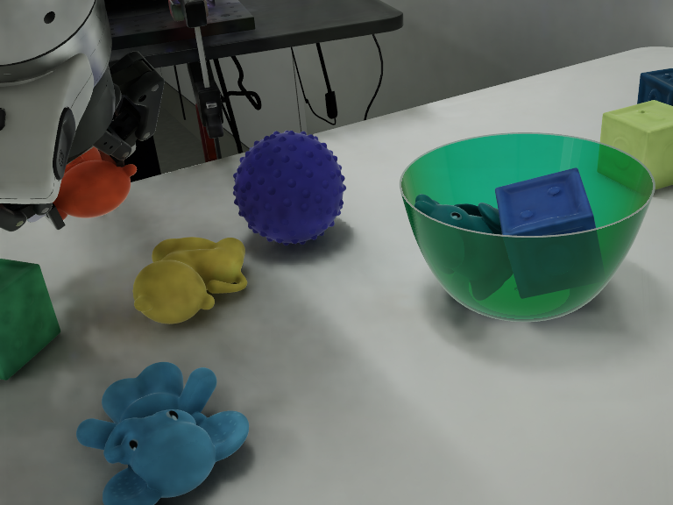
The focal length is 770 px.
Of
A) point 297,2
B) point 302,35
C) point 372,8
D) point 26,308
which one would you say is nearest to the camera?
point 26,308

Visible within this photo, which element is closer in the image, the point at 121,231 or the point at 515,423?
the point at 515,423

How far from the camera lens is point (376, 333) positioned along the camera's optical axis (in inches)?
19.08

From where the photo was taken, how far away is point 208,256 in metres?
0.53

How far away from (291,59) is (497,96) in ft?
4.22

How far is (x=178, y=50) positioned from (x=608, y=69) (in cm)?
50.1

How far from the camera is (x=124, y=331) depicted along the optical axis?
0.51 m

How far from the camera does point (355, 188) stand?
2.213 feet

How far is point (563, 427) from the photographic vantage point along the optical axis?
1.309ft

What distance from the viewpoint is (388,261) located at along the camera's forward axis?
22.07 inches

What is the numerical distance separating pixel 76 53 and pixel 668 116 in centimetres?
47.1

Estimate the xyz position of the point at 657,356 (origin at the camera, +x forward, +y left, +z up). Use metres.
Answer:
(0.442, -0.184, -0.060)

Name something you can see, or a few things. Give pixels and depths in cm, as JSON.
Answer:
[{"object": "purple ball", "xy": [288, 168], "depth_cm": 54.3}, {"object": "yellow toy", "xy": [190, 279], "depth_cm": 50.2}, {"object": "light blue toy", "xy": [149, 422], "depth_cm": 37.6}]

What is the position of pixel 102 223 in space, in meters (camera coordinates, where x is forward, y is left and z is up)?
(0.657, 0.199, 0.025)

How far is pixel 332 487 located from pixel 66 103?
0.719 feet

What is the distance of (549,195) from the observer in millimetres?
479

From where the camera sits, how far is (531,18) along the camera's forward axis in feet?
3.86

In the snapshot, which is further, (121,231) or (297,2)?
(297,2)
